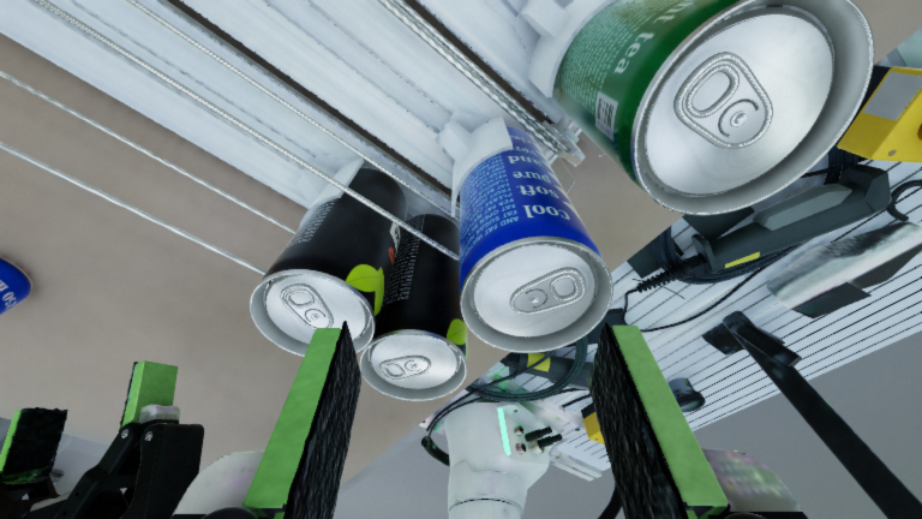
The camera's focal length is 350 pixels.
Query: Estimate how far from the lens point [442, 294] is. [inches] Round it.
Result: 7
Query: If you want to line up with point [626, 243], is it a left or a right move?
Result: right
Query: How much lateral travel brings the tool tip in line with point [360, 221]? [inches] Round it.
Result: left 2
